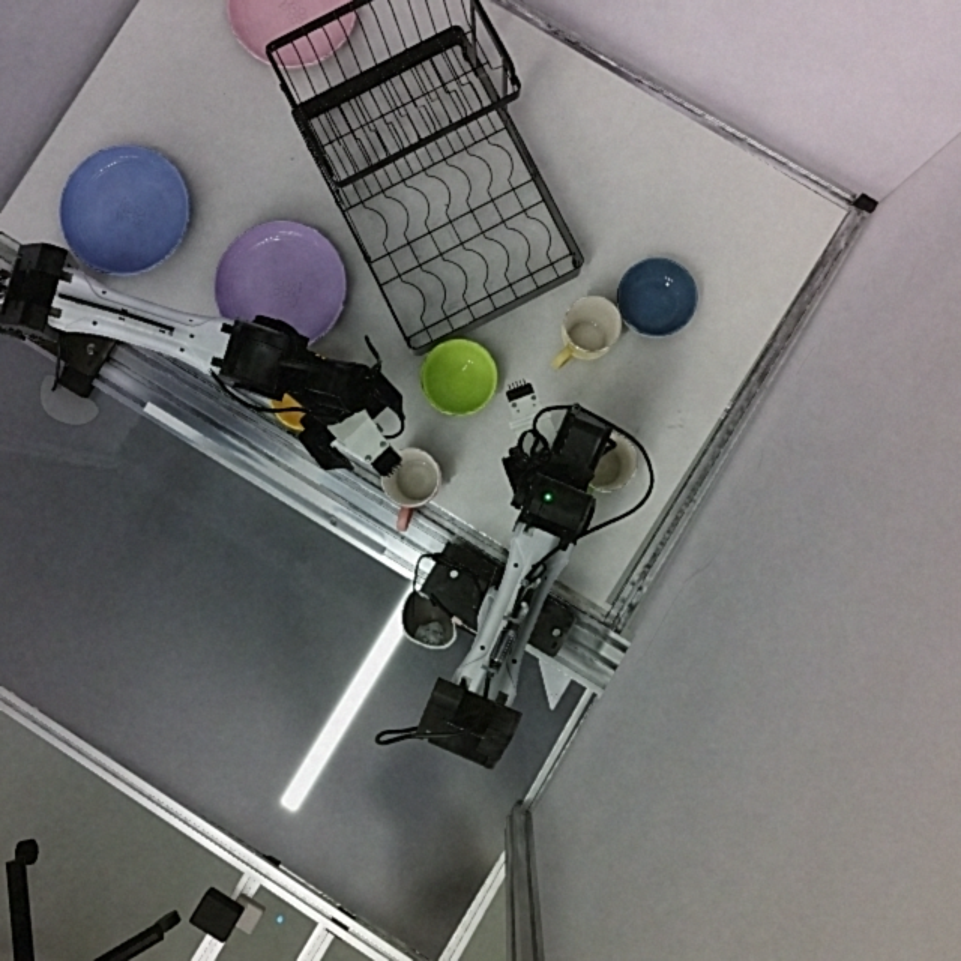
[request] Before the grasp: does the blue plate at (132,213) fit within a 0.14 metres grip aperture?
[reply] no
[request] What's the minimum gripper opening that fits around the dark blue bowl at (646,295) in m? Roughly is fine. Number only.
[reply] 0.1
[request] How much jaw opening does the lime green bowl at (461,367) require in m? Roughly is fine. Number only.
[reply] 0.1
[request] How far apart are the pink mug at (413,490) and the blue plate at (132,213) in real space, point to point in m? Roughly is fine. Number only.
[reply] 0.6
